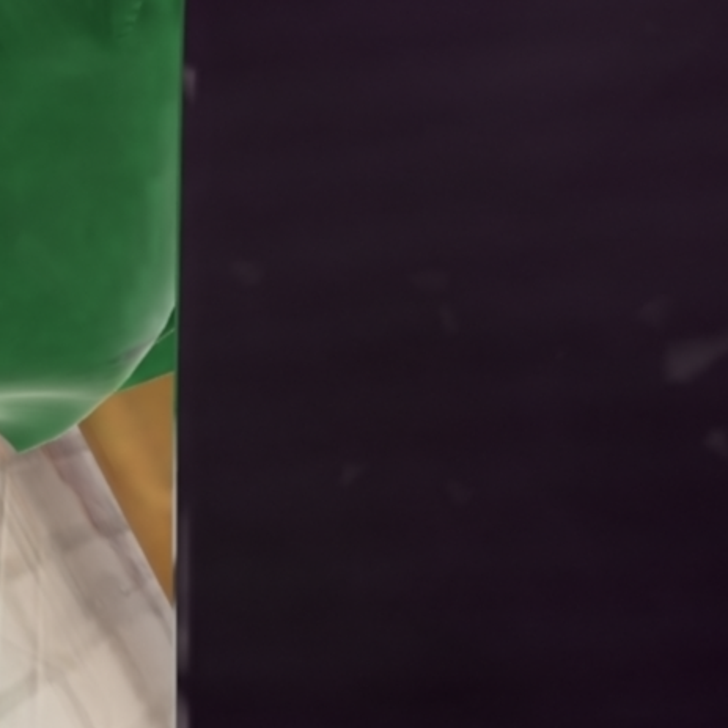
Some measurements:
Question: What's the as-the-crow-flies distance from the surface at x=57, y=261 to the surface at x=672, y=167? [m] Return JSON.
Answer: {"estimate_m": 0.287}

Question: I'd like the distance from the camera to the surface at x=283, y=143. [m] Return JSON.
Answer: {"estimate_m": 0.140}

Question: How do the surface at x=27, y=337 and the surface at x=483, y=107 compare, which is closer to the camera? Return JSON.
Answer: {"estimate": "surface at x=483, y=107"}

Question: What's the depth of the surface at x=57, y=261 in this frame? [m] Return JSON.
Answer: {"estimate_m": 0.404}

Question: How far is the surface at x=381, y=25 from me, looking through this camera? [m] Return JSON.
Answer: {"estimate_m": 0.139}

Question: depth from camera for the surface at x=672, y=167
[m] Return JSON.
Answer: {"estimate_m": 0.133}

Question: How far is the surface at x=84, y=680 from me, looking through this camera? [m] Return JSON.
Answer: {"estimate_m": 0.903}

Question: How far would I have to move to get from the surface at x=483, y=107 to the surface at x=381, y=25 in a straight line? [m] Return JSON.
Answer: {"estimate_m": 0.011}

